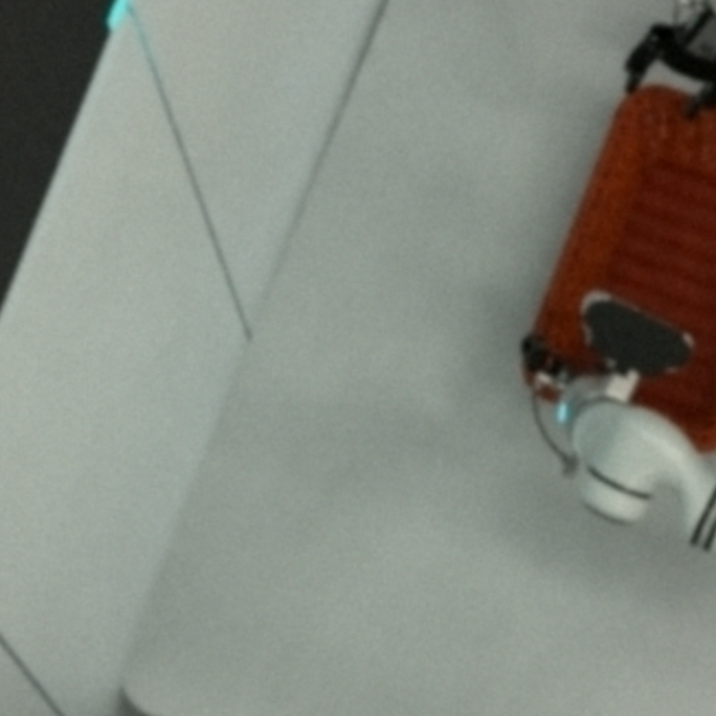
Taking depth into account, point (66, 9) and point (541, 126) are 1.0 metres apart.
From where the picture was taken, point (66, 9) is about 5.2 metres away.
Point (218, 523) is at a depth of 4.3 metres.
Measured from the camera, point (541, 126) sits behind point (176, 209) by 0.6 metres.
